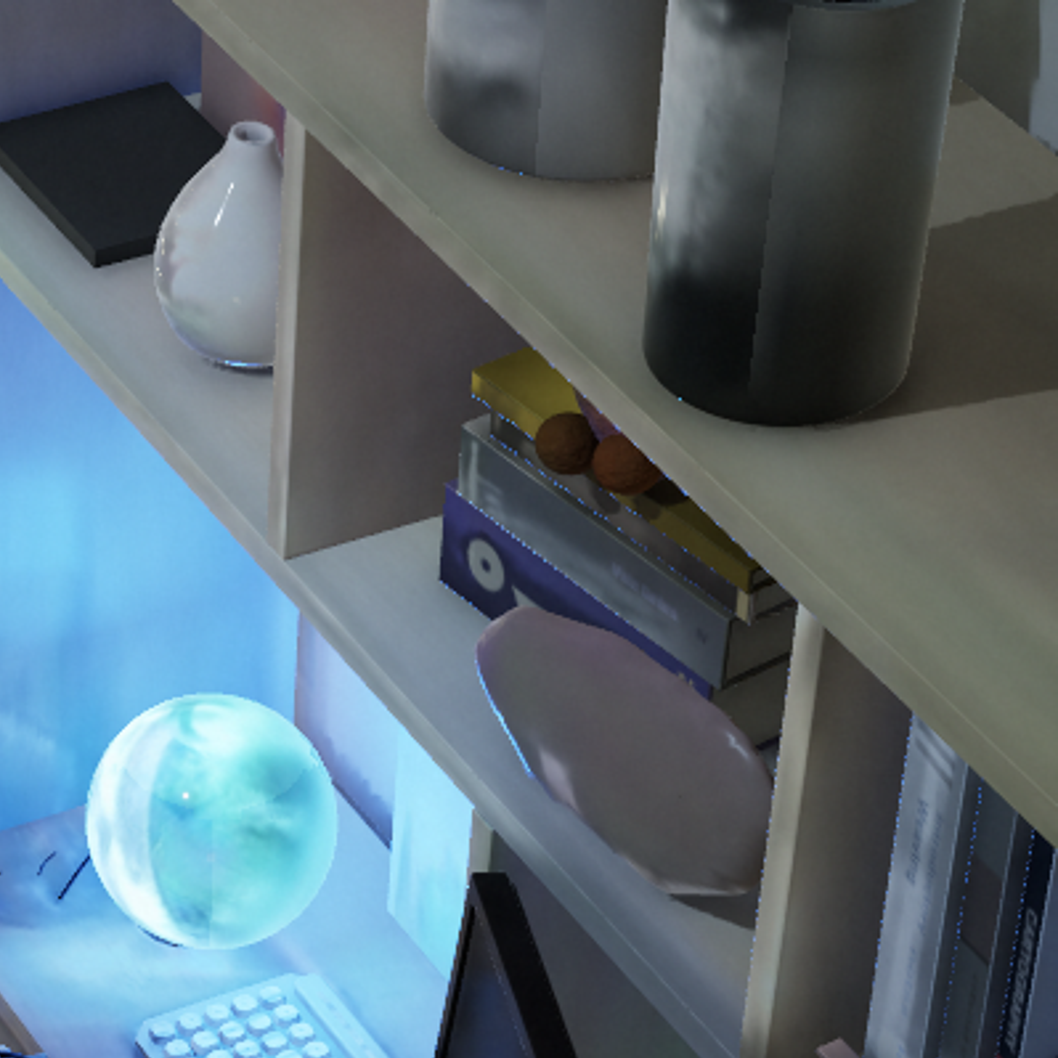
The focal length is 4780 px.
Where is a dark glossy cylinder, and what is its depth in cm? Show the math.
Location: (788, 123)
Opposite edges: (652, 197), (930, 218)
Apparent size = sqrt((930 - 652)^2 + (218 - 197)^2) = 279 px
Physical size ≈ 10.5 cm
Distance from the camera = focal length * physical size / apparent size = 4780 * 10.5 / 279 = 179.9 cm
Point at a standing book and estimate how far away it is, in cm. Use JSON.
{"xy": [979, 977], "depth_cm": 183.4}
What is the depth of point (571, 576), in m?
2.124
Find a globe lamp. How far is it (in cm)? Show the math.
Location: (194, 778)
Opposite edges: (212, 694), (212, 948)
Apparent size = 948 - 694 = 254 px
Physical size ≈ 14.3 cm
Distance from the camera = focal length * physical size / apparent size = 4780 * 14.3 / 254 = 269.1 cm
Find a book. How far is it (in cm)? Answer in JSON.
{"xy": [542, 515], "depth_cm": 212.6}
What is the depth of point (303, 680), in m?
2.924
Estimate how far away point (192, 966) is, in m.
2.715
